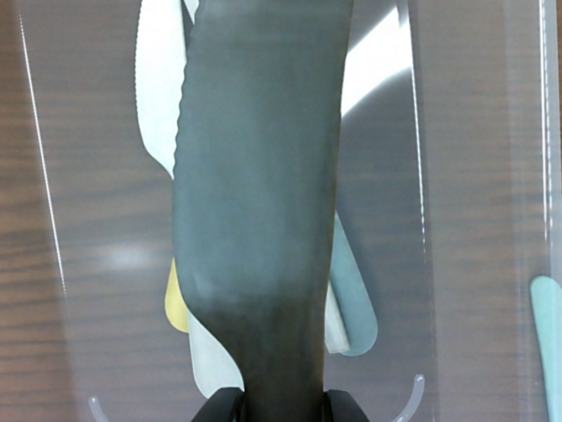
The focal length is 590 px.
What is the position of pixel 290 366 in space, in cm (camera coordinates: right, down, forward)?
(0.1, 2.2, 8.5)

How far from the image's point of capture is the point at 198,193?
0.255ft

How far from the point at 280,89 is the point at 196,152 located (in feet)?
0.045

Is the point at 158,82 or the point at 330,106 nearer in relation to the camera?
the point at 330,106

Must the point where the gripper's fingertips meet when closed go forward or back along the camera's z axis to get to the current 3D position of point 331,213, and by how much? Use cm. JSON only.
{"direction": "back", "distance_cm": 1.9}

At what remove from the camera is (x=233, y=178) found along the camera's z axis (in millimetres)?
77

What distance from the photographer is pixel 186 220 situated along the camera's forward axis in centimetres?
7.9

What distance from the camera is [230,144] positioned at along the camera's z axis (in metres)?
0.075

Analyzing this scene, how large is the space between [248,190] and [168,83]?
0.159 m

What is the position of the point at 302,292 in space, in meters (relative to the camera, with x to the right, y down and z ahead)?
(0.003, 0.011, 0.081)

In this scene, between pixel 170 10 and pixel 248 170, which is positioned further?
pixel 170 10

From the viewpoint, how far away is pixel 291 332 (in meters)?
0.083

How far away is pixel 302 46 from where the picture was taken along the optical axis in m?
0.070

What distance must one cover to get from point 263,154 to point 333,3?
0.066 ft

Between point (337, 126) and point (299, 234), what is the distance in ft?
0.050

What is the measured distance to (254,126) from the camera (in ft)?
0.242

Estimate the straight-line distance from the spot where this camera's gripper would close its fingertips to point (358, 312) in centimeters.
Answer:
14.4

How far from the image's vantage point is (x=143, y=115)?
227 mm

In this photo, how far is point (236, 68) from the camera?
0.072 m

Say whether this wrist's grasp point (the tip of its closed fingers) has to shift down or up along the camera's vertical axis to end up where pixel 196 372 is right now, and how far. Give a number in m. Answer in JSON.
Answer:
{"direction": "down", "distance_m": 0.030}

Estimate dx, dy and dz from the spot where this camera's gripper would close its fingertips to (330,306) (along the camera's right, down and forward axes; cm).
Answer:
(1.9, 0.3, 13.5)

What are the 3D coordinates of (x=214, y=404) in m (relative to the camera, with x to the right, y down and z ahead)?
(-0.010, 0.028, 0.085)

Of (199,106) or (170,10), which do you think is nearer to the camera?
(199,106)

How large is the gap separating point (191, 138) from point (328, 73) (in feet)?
0.063
